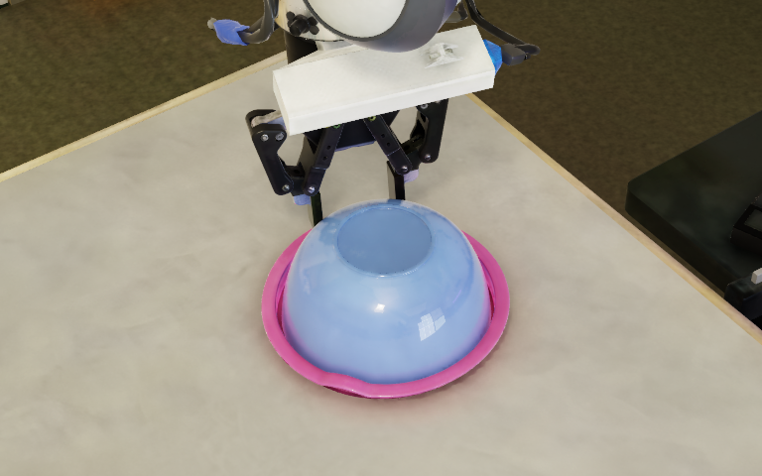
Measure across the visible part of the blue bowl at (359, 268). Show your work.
Physical span: about 14.2 cm
Edge pixels: (283, 291), (489, 291)
Apparent span = 489 - 283 = 206 px
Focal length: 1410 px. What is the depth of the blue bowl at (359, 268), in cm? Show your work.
Depth = focal length * physical span / apparent span = 1410 * 14.2 / 206 = 97.2 cm
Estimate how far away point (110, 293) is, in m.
1.034
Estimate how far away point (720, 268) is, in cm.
107.8
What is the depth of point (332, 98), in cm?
85.3
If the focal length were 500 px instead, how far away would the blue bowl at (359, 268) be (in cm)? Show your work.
Depth = focal length * physical span / apparent span = 500 * 14.2 / 206 = 34.5 cm
